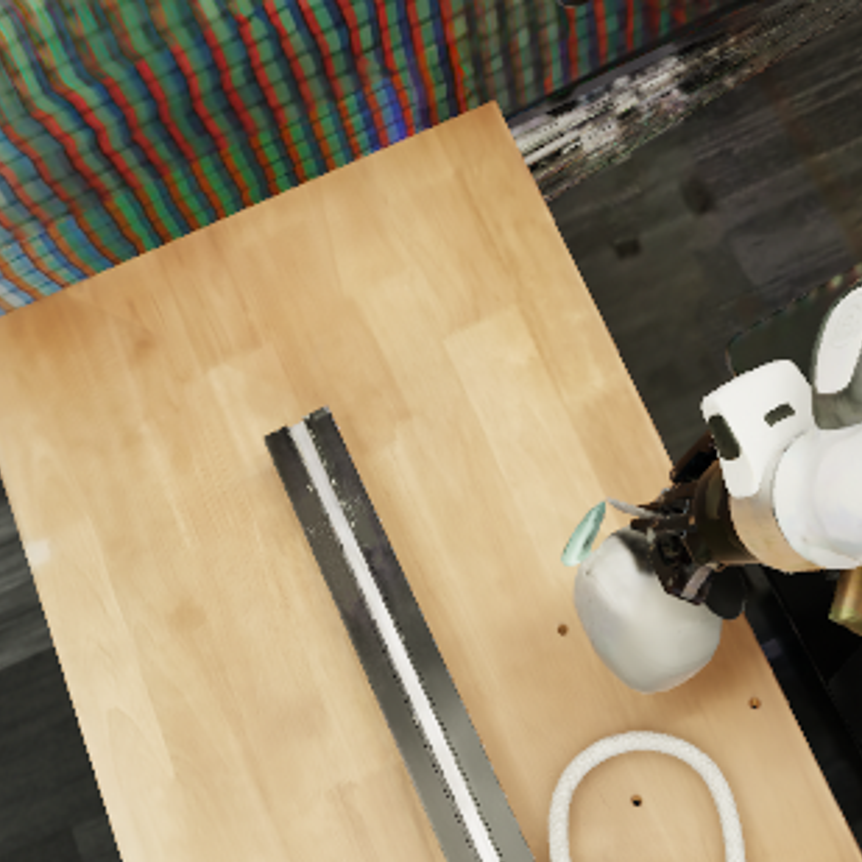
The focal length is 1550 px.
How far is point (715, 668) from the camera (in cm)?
135.3
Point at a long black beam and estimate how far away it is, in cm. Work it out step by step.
Position in the image: (422, 715)
Endpoints: (368, 679), (437, 648)
Span in pixels = sqrt((437 - 368)^2 + (679 - 648)^2) = 76 px
Physical span ≈ 6.6 cm
Distance = focal length * physical span / span in pixels = 1550 * 6.6 / 76 = 134.6 cm
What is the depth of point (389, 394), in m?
1.49
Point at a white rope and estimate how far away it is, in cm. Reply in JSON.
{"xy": [634, 737], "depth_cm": 133.5}
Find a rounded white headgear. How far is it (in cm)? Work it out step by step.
Position in the image: (679, 631)
Endpoints: (563, 547), (716, 649)
Span in pixels = sqrt((716 - 563)^2 + (649 - 547)^2) = 184 px
Physical span ≈ 13.7 cm
Distance = focal length * physical span / span in pixels = 1550 * 13.7 / 184 = 115.4 cm
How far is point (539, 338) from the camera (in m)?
1.48
